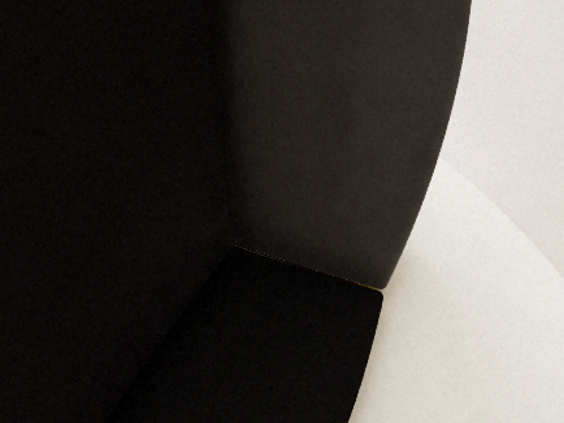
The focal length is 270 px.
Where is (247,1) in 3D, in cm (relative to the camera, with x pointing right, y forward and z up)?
(-1.2, 7.2, 7.0)

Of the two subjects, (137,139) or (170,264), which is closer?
(137,139)

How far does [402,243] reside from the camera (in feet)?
0.347

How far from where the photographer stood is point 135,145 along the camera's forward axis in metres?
0.061

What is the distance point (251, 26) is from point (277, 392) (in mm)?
130

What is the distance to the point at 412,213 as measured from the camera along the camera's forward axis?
96mm

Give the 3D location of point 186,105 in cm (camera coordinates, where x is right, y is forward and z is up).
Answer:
(-2.9, 7.5, 3.2)

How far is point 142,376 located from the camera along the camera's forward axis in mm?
85

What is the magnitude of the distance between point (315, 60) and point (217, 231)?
0.077 metres

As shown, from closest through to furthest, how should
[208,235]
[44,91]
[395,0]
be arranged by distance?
1. [44,91]
2. [395,0]
3. [208,235]

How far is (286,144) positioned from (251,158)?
0.018 metres

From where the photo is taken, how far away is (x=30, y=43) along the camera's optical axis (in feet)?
0.088

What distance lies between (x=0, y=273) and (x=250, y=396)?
0.288 feet

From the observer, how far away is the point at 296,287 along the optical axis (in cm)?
12.4

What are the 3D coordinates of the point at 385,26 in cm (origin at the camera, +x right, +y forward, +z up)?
(3.0, 6.2, 5.4)

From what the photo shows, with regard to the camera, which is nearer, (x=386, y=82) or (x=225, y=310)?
(x=386, y=82)

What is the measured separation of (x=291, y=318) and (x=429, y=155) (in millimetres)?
85

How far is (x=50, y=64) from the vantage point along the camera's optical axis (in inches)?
1.29

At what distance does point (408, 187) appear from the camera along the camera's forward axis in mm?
90

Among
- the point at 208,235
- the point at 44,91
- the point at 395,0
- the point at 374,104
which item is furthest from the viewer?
the point at 208,235

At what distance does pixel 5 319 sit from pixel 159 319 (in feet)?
0.191

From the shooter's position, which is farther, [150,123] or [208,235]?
[208,235]

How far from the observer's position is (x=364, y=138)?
3.42 inches
